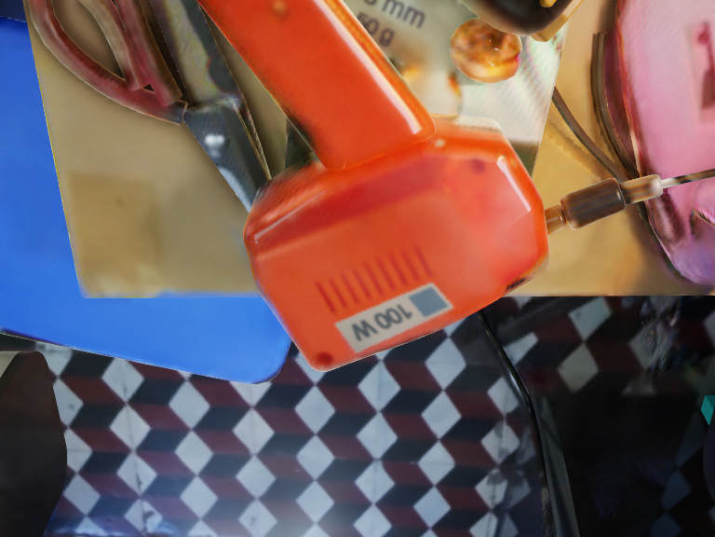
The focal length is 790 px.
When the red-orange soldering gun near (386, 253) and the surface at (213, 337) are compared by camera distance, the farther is the surface at (213, 337).
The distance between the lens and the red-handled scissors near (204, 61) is 36.7 cm.
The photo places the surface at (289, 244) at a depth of 29.0 cm.
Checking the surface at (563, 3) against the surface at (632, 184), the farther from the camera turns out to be the surface at (632, 184).
